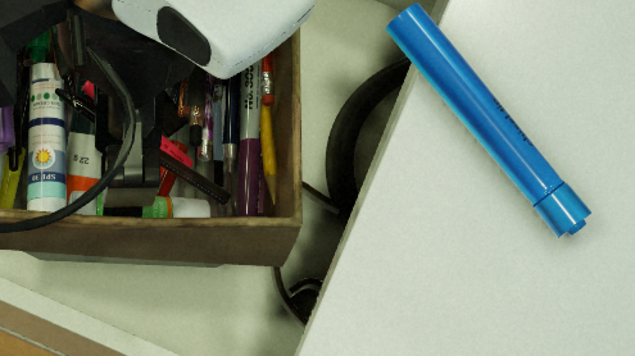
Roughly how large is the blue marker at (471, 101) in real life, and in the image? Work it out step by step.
Actual size ≈ 10.0 cm
Edges: (400, 14), (548, 194)
Size in the image = sqrt((548 - 400)^2 + (194 - 14)^2) = 233 px
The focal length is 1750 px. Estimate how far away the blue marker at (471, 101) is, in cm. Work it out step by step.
Distance from the camera = focal length * actual size / size in the image = 1750 * 10.0 / 233 = 75.1 cm
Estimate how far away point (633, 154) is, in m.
0.77
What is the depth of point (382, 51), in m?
1.19
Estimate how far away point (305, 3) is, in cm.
81.5
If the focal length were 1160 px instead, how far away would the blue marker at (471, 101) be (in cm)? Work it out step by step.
Distance from the camera = focal length * actual size / size in the image = 1160 * 10.0 / 233 = 49.8 cm
